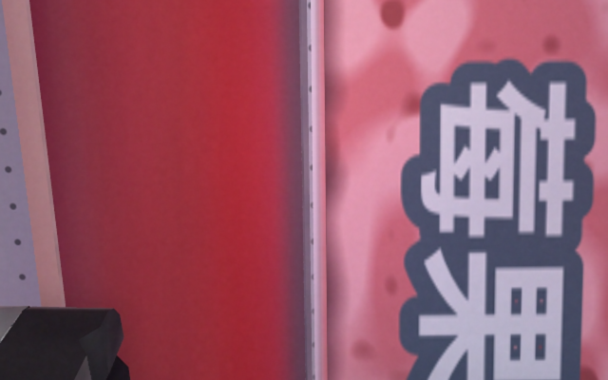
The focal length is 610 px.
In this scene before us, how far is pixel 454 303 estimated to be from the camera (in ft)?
0.20

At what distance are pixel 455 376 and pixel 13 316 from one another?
1.86 inches

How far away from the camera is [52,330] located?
0.07 metres

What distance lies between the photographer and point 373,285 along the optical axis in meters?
0.06

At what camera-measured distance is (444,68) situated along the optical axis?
58 millimetres

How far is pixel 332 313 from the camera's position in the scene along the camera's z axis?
61 millimetres

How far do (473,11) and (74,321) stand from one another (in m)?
0.05

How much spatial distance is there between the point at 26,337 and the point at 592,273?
58 mm

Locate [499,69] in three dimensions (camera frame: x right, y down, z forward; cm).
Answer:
(1.8, -1.1, 5.8)

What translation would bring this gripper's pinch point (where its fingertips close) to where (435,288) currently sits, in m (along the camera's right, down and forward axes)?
(-0.001, -0.010, -0.016)

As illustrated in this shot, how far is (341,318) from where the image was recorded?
0.199ft

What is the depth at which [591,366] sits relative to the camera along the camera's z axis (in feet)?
0.20

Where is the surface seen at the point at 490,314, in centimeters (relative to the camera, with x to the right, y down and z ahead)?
(1.8, 1.2, 6.0)

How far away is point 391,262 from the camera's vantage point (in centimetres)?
6.0

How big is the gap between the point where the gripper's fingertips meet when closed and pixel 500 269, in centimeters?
2.1

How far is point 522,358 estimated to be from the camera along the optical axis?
61mm

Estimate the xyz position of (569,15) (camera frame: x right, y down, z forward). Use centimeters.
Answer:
(2.5, -1.6, 5.8)
